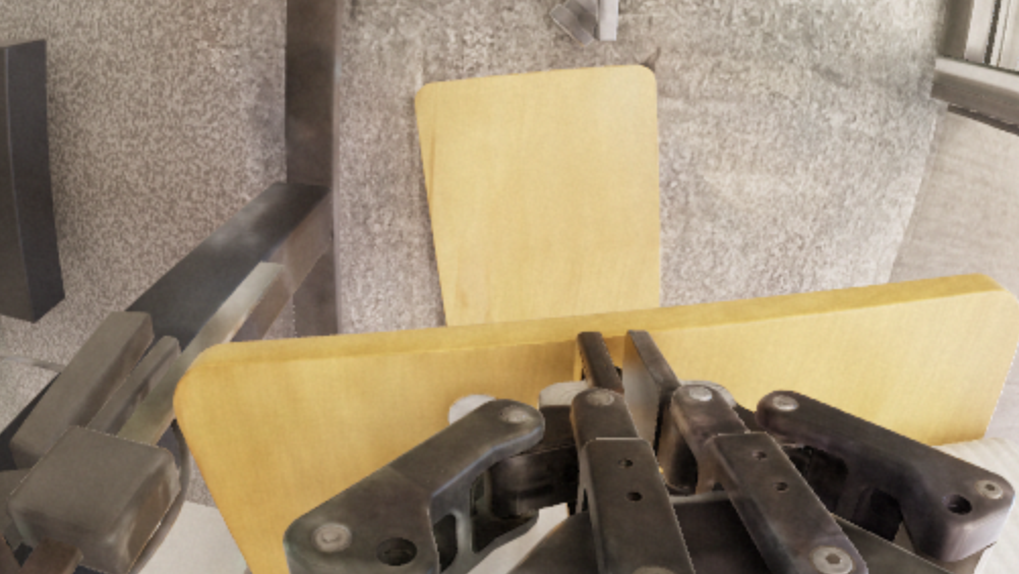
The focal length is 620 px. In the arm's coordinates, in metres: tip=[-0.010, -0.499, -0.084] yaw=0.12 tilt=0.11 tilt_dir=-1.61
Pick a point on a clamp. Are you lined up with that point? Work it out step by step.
Clamp: at (88, 440)
Where the gripper would land: (605, 347)
Gap right in the image ≈ -0.187 m
Gap up in the image ≈ -0.049 m
Image right, in the arm's axes = (cos(yaw), sin(yaw)) = (cos(0.12), sin(0.12)) = (0.993, 0.120)
Image up, in the arm's axes = (-sin(yaw), cos(yaw)) = (-0.120, 0.993)
Move = gap right · image right + gap up · image up = -0.187 · (0.993, 0.120) + (-0.049) · (-0.120, 0.993) = (-0.180, -0.071) m
Target = tip + move = (-0.010, -0.499) + (-0.180, -0.071) = (-0.190, -0.570) m
Length of the move = √((-0.180)² + (-0.071)²) = 0.193 m
Lined up (within 0.02 m)? 0.193 ≥ 0.02, so no
